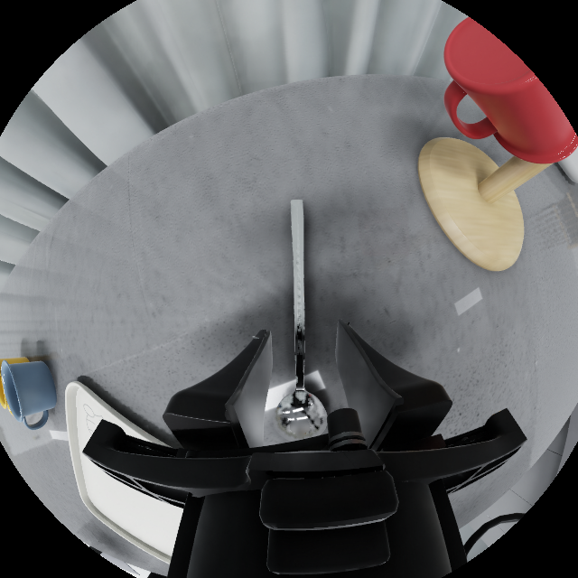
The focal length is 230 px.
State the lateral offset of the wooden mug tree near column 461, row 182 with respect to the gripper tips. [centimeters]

14.9 cm to the right or so.

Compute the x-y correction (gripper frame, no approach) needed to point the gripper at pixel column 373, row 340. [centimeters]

Shift 5.1 cm to the right and 1.9 cm down.

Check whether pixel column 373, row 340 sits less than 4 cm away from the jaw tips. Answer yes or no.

No.

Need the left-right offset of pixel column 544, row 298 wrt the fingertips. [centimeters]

Should be 29.5 cm to the right.

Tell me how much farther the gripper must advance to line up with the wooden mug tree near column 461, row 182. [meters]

Approx. 0.077 m.

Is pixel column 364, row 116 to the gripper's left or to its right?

Looks like right.

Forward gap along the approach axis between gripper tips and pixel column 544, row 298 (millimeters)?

32 mm in the pointing direction.

